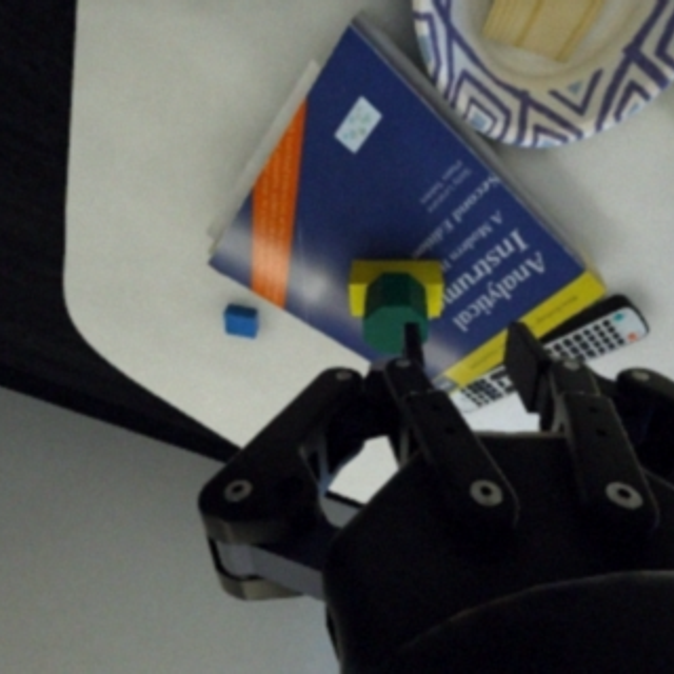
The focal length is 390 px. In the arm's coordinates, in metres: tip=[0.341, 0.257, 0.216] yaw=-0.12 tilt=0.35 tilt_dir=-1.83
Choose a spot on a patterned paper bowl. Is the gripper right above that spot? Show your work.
Patterned paper bowl: at (635, 51)
Going straight down, the gripper lands at: (448, 210)
Error right in the image ≈ 0.092 m
Error up in the image ≈ 0.081 m
Image right, in the arm's axes = (cos(yaw), sin(yaw)) = (cos(-0.12), sin(-0.12)) = (0.993, -0.120)
Image up, in the arm's axes = (-sin(yaw), cos(yaw)) = (0.120, 0.993)
Move = error right * image right + error up * image up = 0.092 * (0.993, -0.120) + 0.081 * (0.120, 0.993) = (0.101, 0.069) m
New position = tip + move = (0.341, 0.257) + (0.101, 0.069) = (0.442, 0.326) m
Distance to move = sqrt(0.101^2 + 0.069^2) = 0.122 m
Lined up (within 0.02 m)? 0.122 >= 0.02, so no
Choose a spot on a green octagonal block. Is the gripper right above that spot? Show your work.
Green octagonal block: at (384, 321)
Going straight down, the gripper lands at: (448, 210)
Error right in the image ≈ -0.037 m
Error up in the image ≈ -0.035 m
Image right, in the arm's axes = (cos(yaw), sin(yaw)) = (cos(-0.12), sin(-0.12)) = (0.993, -0.120)
Image up, in the arm's axes = (-sin(yaw), cos(yaw)) = (0.120, 0.993)
Move = error right * image right + error up * image up = -0.037 * (0.993, -0.120) + (-0.035) * (0.120, 0.993) = (-0.041, -0.030) m
New position = tip + move = (0.341, 0.257) + (-0.041, -0.030) = (0.300, 0.227) m
Distance to move = sqrt((-0.041)^2 + (-0.030)^2) = 0.051 m
Lined up (within 0.02 m)? 0.051 >= 0.02, so no
